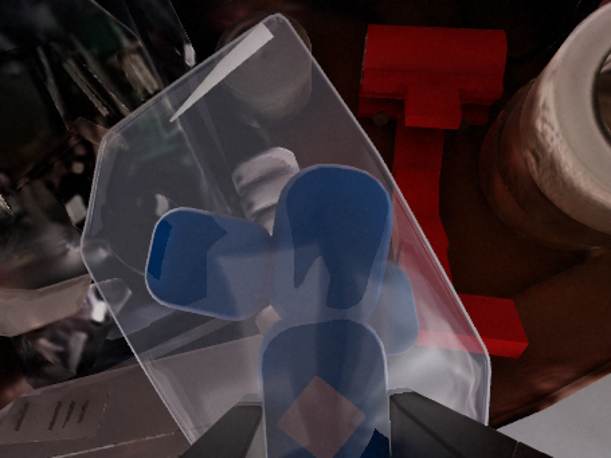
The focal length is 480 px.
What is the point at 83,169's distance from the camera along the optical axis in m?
0.161

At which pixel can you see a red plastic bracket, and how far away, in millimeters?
(422, 78), 219 millimeters

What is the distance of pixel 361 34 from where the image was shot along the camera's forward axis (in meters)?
0.254

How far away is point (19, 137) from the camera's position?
15.9cm

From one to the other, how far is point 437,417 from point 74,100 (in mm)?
150

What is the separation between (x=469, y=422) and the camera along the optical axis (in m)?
0.080

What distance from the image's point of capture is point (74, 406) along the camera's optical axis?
0.475 feet

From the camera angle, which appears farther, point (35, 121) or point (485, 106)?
point (485, 106)

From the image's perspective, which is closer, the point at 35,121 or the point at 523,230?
the point at 35,121

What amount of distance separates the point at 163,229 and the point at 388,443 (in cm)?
6.4

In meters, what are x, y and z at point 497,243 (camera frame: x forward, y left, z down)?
(0.221, -0.082, 0.008)

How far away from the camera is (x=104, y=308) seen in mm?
158

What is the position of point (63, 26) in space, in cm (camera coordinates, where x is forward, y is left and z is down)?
(16.1, 8.0, -6.6)

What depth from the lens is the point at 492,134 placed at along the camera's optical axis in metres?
0.219

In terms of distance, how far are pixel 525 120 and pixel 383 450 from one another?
5.26 inches

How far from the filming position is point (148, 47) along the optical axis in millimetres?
200

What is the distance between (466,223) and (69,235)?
0.539 feet
